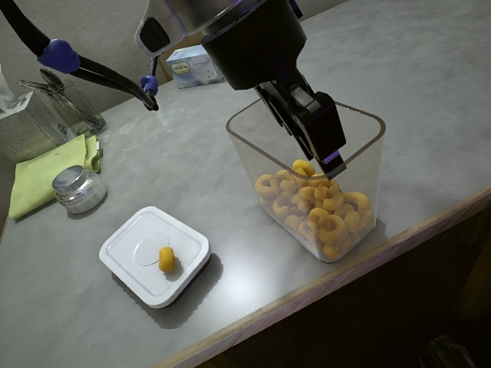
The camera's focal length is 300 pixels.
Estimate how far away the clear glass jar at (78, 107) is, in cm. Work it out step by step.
Actual size ≈ 8.0 cm
Edges: (62, 120), (90, 100)
Apparent size = √((90 − 62)² + (120 − 100)²) = 34 px
Depth = focal length × actual size / apparent size = 300 × 8.0 / 34 = 70.6 cm
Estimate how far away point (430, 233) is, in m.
0.366
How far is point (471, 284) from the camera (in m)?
0.793
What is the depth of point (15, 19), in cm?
13.5
